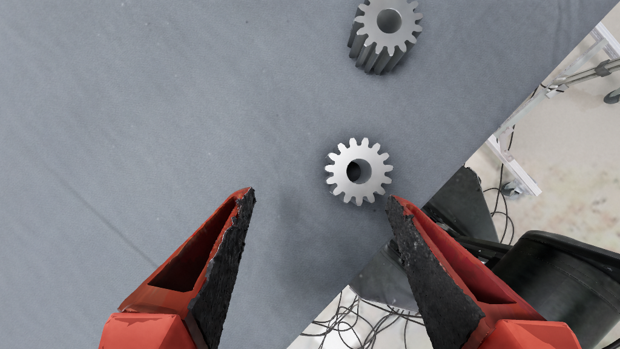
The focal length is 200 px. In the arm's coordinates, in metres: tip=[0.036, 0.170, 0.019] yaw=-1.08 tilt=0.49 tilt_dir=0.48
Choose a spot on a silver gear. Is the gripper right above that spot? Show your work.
Silver gear: at (378, 169)
Spot straight below the gripper: (317, 194)
Error right in the picture ~ 0.035 m
Error up in the picture ~ 0.019 m
Picture right, in the arm's axes = (cos(yaw), sin(yaw)) = (cos(-1.08), sin(-1.08)) = (0.471, -0.882)
Picture up, in the arm's axes = (-sin(yaw), cos(yaw)) = (0.882, 0.471)
Move = error right * picture right + error up * picture up = 0.035 * (0.471, -0.882) + 0.019 * (0.882, 0.471) = (0.033, -0.022) m
New position = tip + move = (0.036, 0.170) + (0.033, -0.022) = (0.069, 0.148) m
Distance to move = sqrt(0.033**2 + (-0.022)**2) = 0.040 m
Lined up (within 0.02 m)? 0.040 >= 0.02, so no
